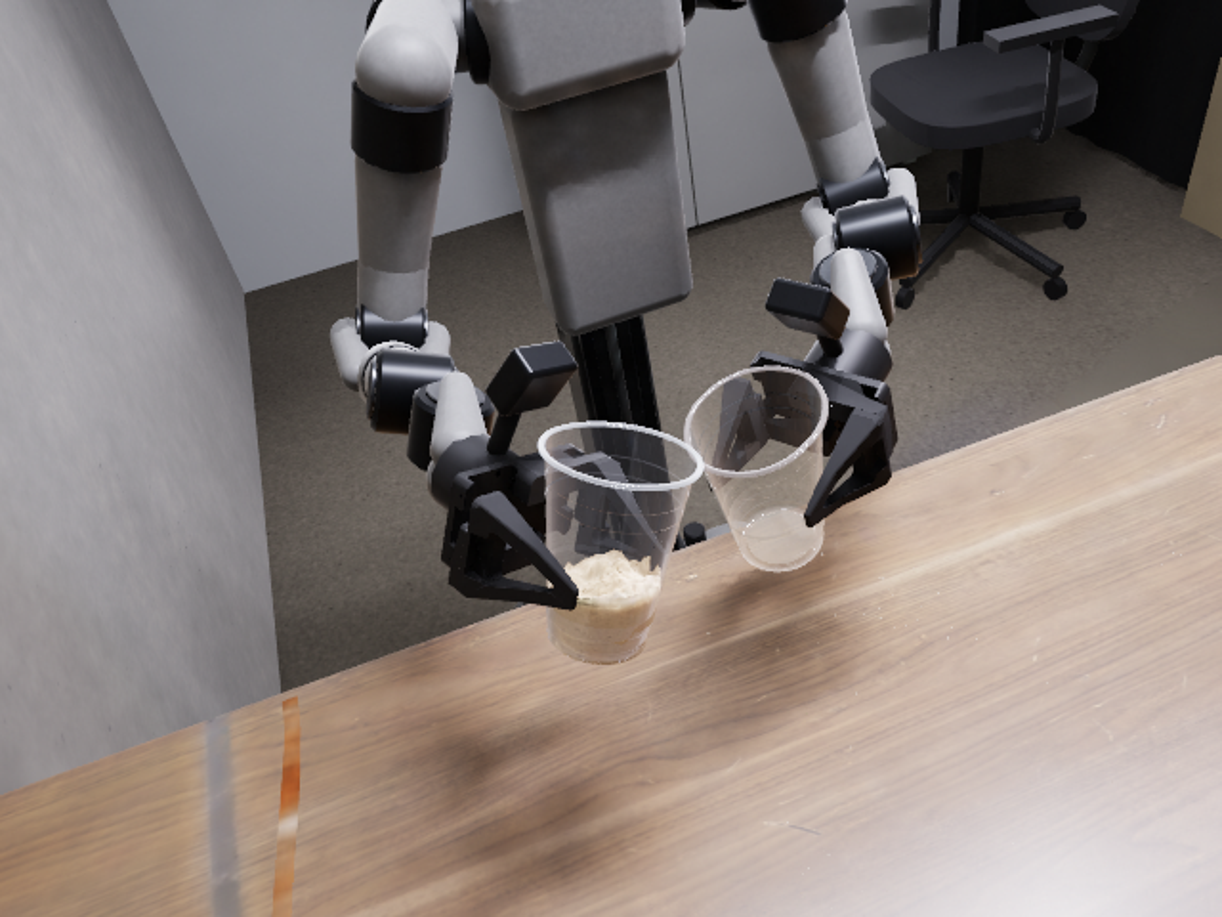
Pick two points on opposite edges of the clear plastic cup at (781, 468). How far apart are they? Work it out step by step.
Actual size ~ 13.6 cm
Opposite edges: (733, 374), (820, 546)
Size in pixels = sqrt((820 - 733)**2 + (546 - 374)**2) = 193 px
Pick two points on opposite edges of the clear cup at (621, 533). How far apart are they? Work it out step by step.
Actual size ~ 14.1 cm
Opposite edges: (621, 424), (621, 660)
Size in pixels = 660 - 424 = 236 px
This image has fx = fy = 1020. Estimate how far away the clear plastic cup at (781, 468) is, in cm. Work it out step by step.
Depth = focal length * actual size / size in pixels = 1020 * 13.6 / 193 = 71.9 cm
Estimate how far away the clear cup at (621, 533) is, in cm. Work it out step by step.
Depth = focal length * actual size / size in pixels = 1020 * 14.1 / 236 = 60.9 cm
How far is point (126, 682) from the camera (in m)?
1.253
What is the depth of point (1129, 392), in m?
0.953
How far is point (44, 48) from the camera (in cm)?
191.9
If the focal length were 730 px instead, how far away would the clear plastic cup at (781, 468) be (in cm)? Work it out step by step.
Depth = focal length * actual size / size in pixels = 730 * 13.6 / 193 = 51.4 cm
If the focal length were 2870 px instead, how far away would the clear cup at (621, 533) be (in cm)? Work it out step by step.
Depth = focal length * actual size / size in pixels = 2870 * 14.1 / 236 = 171.5 cm
